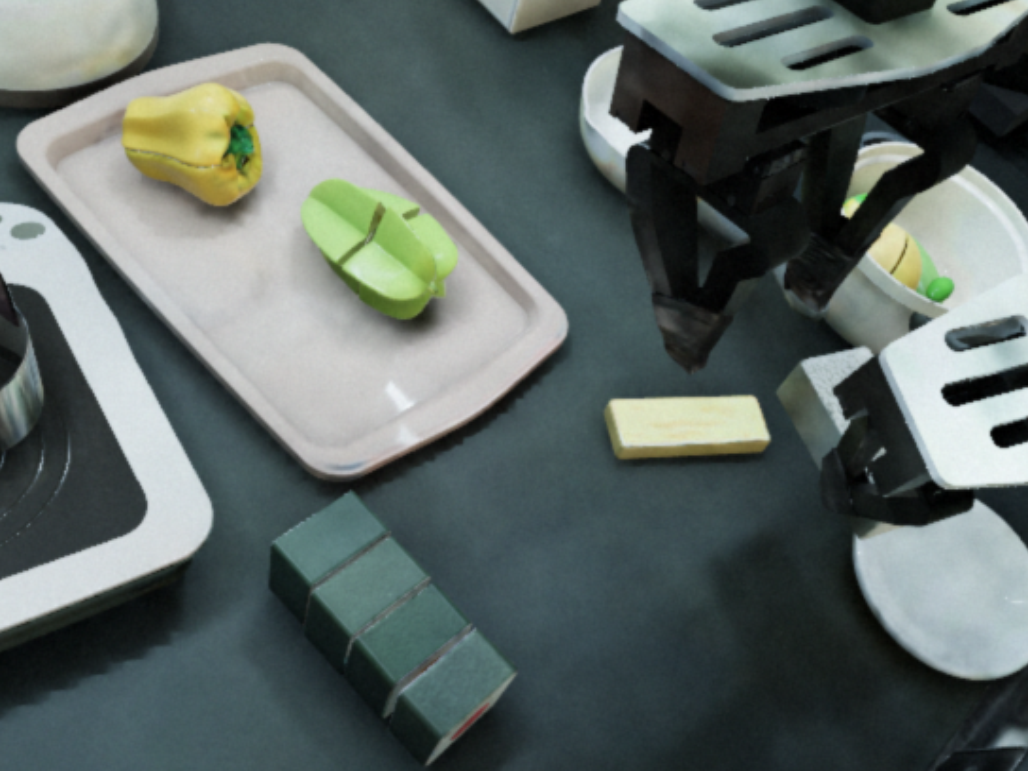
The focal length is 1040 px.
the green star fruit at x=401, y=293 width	1.5 in
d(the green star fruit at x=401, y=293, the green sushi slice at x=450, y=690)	7.0 in
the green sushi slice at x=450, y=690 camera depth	13.7 in
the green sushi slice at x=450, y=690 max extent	1.9 in
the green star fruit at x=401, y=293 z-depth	17.2 in
